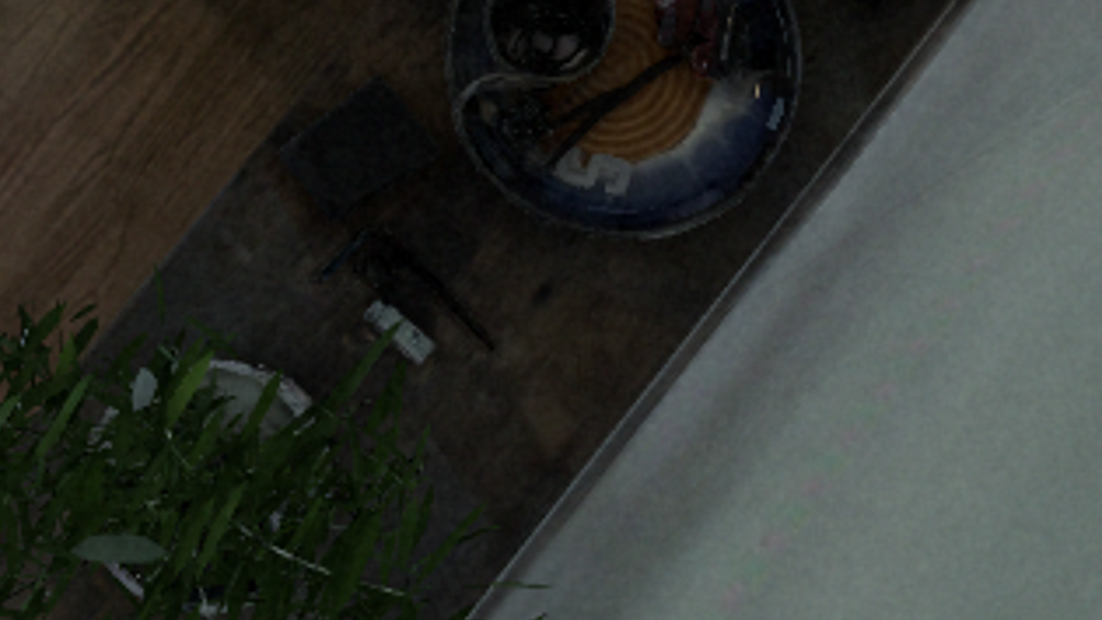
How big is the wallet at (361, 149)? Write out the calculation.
Physical size ≈ 10.3 cm
Opposite edges: (308, 190), (411, 112)
Size in the image = sqrt((411 - 308)^2 + (190 - 112)^2) = 129 px
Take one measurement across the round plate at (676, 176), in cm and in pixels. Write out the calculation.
Physical size ≈ 28.2 cm
Opposite edges: (445, 19), (797, 107)
Size in the image = sqrt((797 - 445)^2 + (107 - 19)^2) = 363 px
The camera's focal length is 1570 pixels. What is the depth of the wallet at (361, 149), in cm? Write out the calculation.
Depth = focal length * physical size / size in the image = 1570 * 10.3 / 129 = 125.4 cm
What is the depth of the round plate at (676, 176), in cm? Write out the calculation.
Depth = focal length * physical size / size in the image = 1570 * 28.2 / 363 = 122.0 cm
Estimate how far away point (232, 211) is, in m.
1.267
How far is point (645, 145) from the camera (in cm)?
124.7
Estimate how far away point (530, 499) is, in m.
1.219
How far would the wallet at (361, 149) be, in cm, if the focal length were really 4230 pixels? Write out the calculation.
Depth = focal length * physical size / size in the image = 4230 * 10.3 / 129 = 337.7 cm
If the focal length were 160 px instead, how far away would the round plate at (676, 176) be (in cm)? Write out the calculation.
Depth = focal length * physical size / size in the image = 160 * 28.2 / 363 = 12.4 cm
